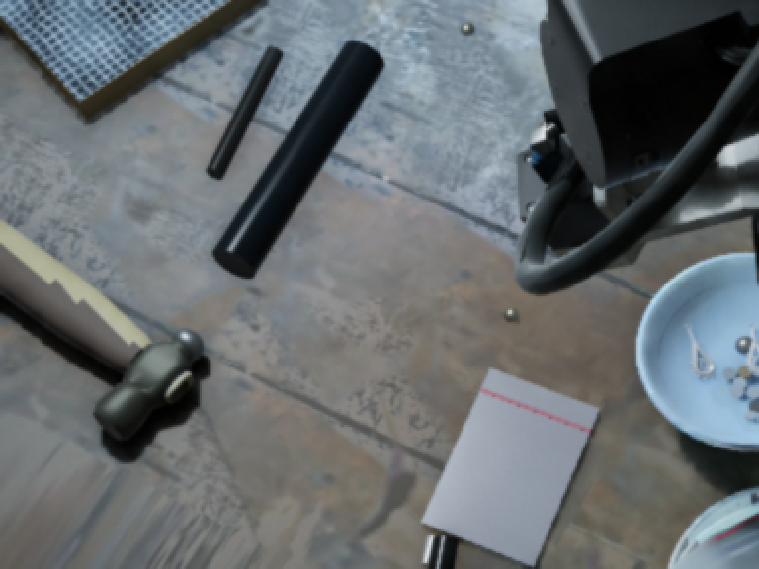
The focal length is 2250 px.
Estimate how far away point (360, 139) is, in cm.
100.8
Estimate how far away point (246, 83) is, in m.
1.029
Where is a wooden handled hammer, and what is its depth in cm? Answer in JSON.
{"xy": [72, 315], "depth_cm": 94.9}
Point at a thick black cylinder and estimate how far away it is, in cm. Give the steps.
Pixel: (333, 105)
Edge pixels: (279, 146), (319, 171)
Size in the image = sqrt((319 - 279)**2 + (171 - 146)**2) = 47 px
Physical size ~ 2.1 cm
Depth = focal length * physical size / size in the image = 2250 * 2.1 / 47 = 100.5 cm
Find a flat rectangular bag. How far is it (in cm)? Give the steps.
Pixel: (506, 461)
Edge pixels: (456, 443), (566, 489)
Size in the image = sqrt((566 - 456)**2 + (489 - 443)**2) = 119 px
Physical size ~ 5.0 cm
Depth = focal length * physical size / size in the image = 2250 * 5.0 / 119 = 94.5 cm
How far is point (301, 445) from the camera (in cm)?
93.1
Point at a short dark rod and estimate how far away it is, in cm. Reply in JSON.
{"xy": [212, 168], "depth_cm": 99.6}
